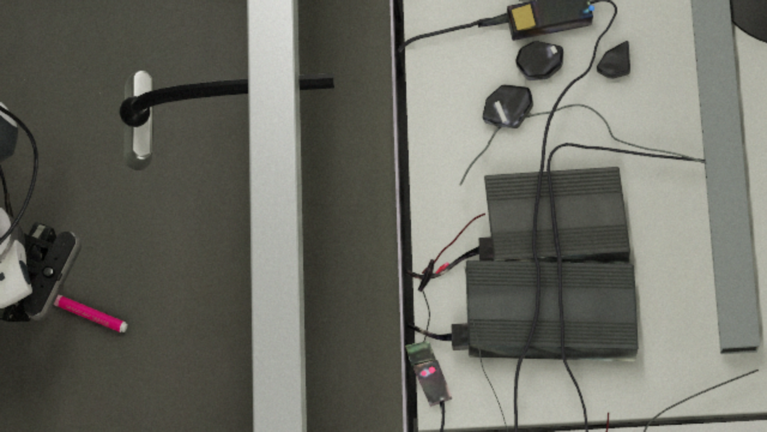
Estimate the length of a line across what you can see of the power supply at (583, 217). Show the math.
Real size ≈ 9.1 cm
Edges: (556, 221), (625, 212)
Apparent size = sqrt((625 - 556)^2 + (221 - 212)^2) = 70 px
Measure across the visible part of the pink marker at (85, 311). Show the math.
Real size ≈ 10.0 cm
Edges: (58, 300), (126, 328)
Apparent size = sqrt((126 - 58)^2 + (328 - 300)^2) = 74 px
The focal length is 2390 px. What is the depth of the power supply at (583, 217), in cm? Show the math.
Distance = focal length * real size / apparent size = 2390 * 9.1 / 70 = 310.7 cm
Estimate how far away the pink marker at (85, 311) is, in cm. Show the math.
Distance = focal length * real size / apparent size = 2390 * 10.0 / 74 = 323.0 cm
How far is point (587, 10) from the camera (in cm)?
324.8
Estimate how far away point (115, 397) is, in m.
3.17
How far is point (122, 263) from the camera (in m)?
3.22
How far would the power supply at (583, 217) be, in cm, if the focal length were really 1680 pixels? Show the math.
Distance = focal length * real size / apparent size = 1680 * 9.1 / 70 = 218.4 cm
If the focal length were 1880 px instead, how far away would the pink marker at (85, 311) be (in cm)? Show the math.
Distance = focal length * real size / apparent size = 1880 * 10.0 / 74 = 254.1 cm
